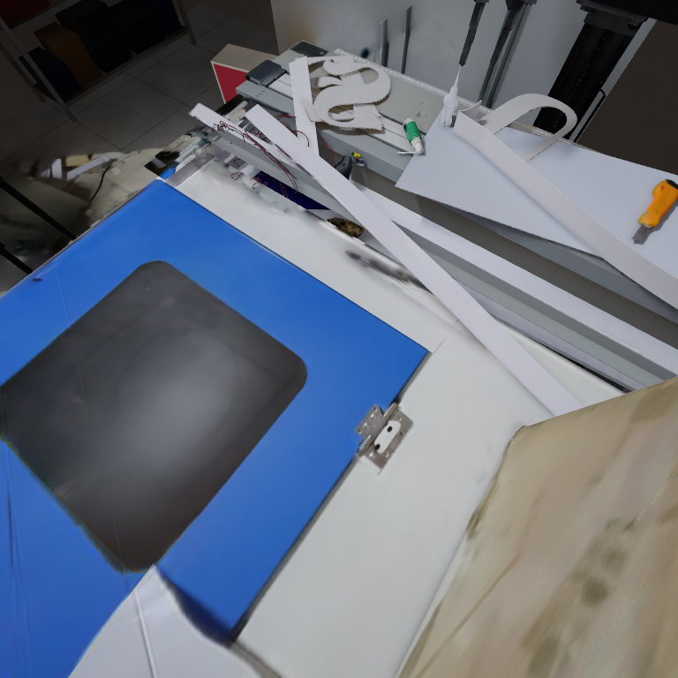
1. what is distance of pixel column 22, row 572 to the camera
0.533 m
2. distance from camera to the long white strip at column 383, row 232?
0.696 m
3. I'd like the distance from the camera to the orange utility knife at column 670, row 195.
0.709 m
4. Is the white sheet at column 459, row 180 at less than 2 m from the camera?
yep
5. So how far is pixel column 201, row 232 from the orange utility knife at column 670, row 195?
1.035 m
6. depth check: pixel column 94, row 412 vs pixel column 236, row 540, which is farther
pixel column 94, row 412
